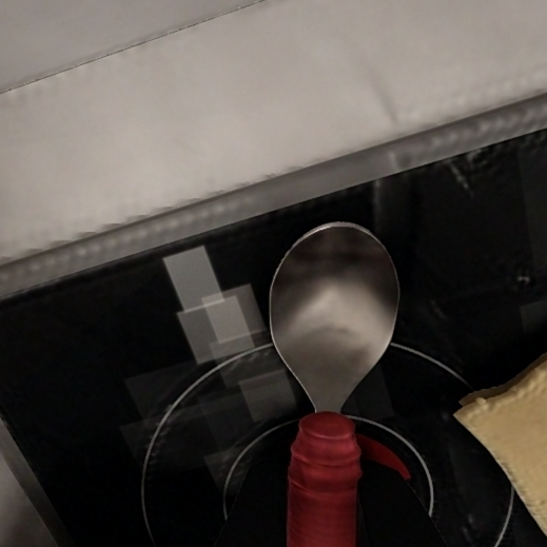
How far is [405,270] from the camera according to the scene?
8.7 centimetres

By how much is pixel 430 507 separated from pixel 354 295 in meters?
0.071

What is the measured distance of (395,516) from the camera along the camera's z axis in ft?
0.265

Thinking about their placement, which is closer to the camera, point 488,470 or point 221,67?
point 221,67

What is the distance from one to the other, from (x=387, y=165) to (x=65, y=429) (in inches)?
4.26

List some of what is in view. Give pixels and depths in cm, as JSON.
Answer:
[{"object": "spoon", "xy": [349, 281], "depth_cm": 8.5}]

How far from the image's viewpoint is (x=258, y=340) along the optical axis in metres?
0.094

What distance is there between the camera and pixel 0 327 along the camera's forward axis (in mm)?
97

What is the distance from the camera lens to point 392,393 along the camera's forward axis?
3.81 inches

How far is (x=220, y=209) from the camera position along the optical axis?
85mm

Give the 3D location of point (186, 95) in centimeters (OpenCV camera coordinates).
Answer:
(-2.0, -4.0, 8.3)

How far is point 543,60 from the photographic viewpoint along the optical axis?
0.252ft

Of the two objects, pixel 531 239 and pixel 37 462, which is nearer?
pixel 531 239

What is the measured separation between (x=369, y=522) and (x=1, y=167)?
11.7cm

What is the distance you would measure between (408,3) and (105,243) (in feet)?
0.283

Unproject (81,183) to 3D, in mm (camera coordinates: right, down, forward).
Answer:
(-45, -21, 90)

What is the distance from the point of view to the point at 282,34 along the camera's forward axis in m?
0.079
